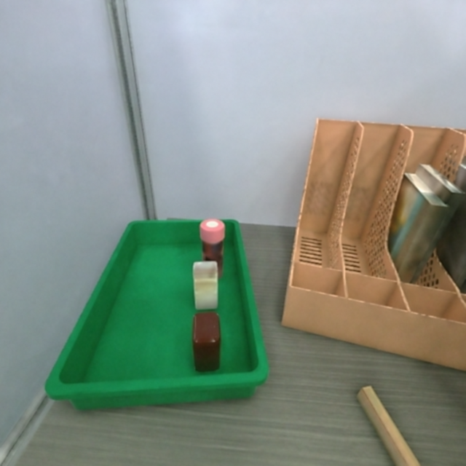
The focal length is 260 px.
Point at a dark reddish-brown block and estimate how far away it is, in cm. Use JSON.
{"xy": [202, 348], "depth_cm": 31.8}
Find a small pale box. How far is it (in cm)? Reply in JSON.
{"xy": [210, 298], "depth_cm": 43.0}
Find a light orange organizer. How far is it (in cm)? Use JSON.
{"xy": [347, 304], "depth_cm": 36.7}
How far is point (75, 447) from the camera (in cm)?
28.2
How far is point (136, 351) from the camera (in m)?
0.377
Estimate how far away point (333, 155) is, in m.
0.565
